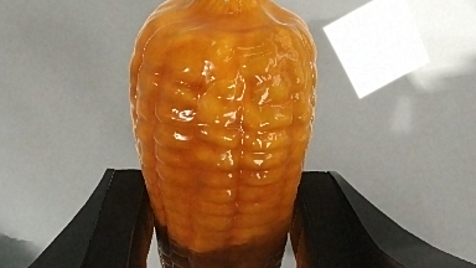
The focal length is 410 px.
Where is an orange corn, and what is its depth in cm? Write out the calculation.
Position in the image: (215, 230)
Opposite edges: (138, 157), (304, 157)
Span in the image = 304 − 138 = 166 px
True span ≈ 3.6 cm
Distance from the camera = focal length × true span / span in the image = 410 × 3.6 / 166 = 8.9 cm
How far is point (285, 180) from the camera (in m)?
0.09
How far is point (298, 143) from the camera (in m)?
0.08
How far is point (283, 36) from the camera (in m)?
0.08
